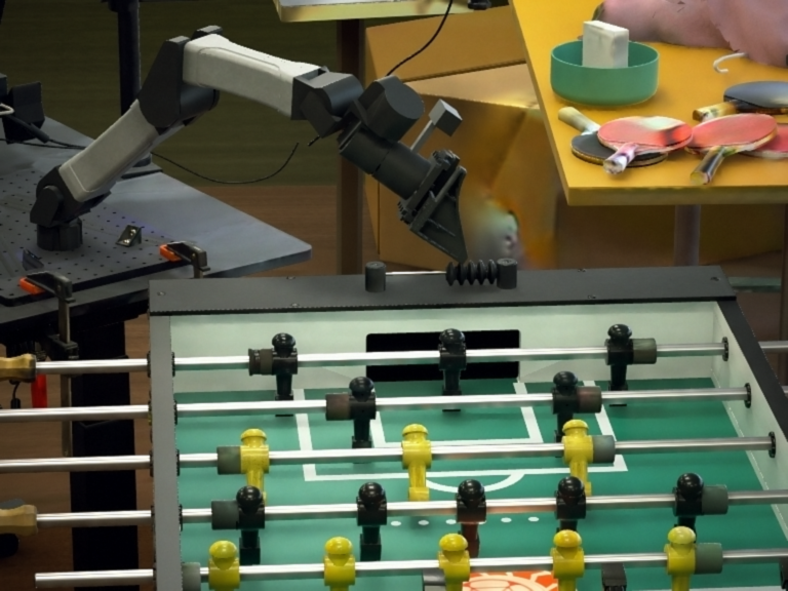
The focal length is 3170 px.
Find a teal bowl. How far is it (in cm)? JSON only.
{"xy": [617, 88], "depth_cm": 501.5}
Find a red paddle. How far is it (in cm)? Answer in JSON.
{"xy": [735, 132], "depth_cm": 482.2}
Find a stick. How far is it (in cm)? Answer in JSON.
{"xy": [450, 349], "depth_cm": 387.1}
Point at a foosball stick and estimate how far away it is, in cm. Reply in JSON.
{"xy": [558, 398], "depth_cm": 374.2}
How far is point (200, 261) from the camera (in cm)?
420.8
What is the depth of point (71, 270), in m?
4.23
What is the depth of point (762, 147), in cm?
480.4
